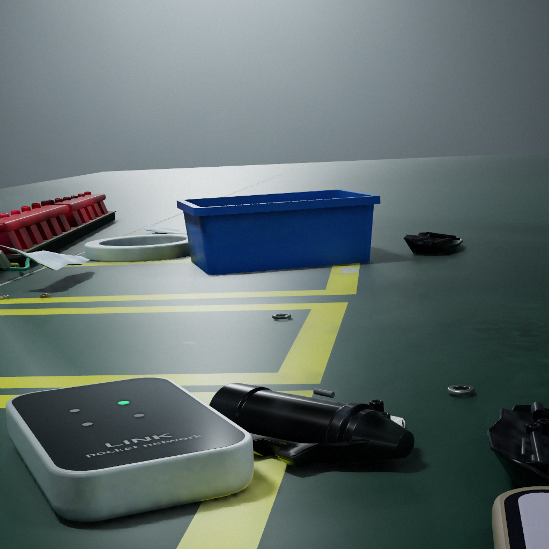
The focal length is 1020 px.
Question: Along the viewing direction, how far away is the white crumpled paper seen at 56,262, in centimeters? Digits only.
Answer: 73.4

Question: Estimate depth: the white tape roll seen at 138,251. [centimeters] Digits only.
Answer: 84.7

Question: Tell me the distance between the camera and the blue bin seen at 340,220. [centimeters] Digits only.
Answer: 76.3

Question: Seen from the camera, which is farther off, the black jagged scrap seen at 435,243 or the black cylinder seen at 310,425?
Answer: black jagged scrap

Question: Can you tell if the spot at pixel 61,338 is more than 100 centimeters away from the camera?
Answer: No.

Question: I'd like the distance from the camera to the spot at pixel 98,292. [centimeters] Digits only.
Answer: 69.7

